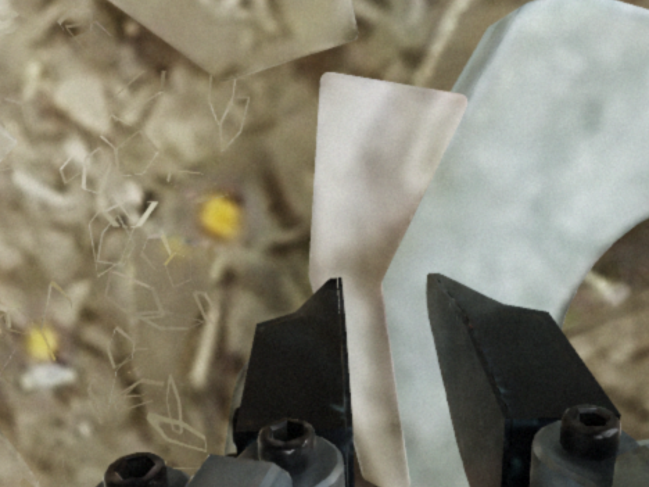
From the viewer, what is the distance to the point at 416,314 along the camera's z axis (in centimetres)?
16.5

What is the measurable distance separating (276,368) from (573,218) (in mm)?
100

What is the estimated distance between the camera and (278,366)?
0.086m

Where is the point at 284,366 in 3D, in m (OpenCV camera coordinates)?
(-0.005, 0.015, 0.086)

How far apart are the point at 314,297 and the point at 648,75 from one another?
0.095 meters

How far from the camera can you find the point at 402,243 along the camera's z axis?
16.3 centimetres

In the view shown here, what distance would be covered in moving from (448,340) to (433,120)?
3.7cm

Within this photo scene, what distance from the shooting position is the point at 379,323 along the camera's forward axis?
0.129 m

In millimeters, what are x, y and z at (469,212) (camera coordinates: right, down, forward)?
(32, -7, 161)

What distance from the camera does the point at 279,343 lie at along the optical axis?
0.092 meters

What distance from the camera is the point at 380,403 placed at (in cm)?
13.2

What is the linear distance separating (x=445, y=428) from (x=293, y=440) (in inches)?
4.45

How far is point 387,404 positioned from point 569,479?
7.0 centimetres

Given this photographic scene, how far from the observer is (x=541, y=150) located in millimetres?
159

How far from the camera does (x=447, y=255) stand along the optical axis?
0.163 metres

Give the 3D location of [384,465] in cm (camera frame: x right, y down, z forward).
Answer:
(1.1, 4.1, 13.4)

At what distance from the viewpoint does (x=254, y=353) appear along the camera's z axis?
8.9cm
